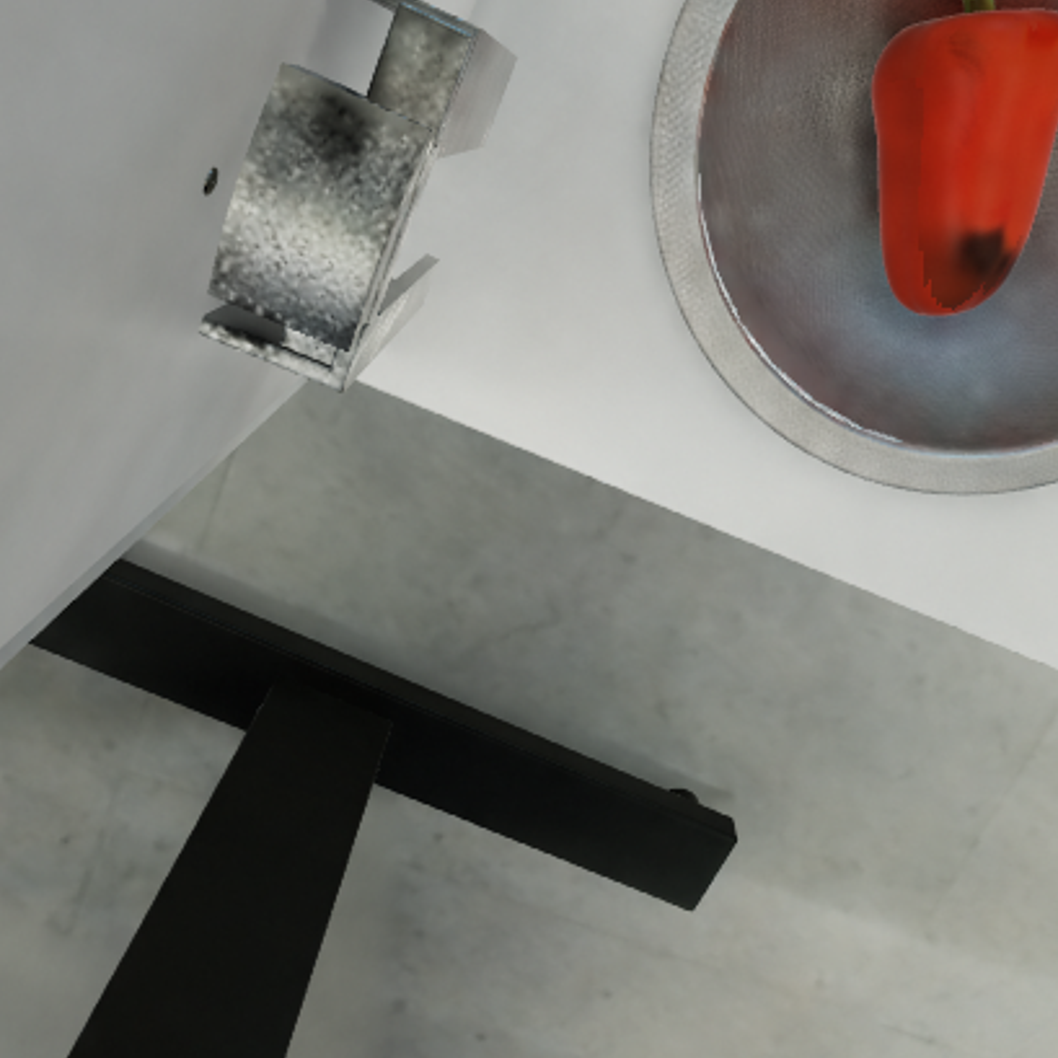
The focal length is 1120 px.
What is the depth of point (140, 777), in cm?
81.4
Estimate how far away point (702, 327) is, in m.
0.269
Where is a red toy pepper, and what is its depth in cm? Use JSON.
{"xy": [945, 133], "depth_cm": 27.8}
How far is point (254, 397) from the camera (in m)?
0.180
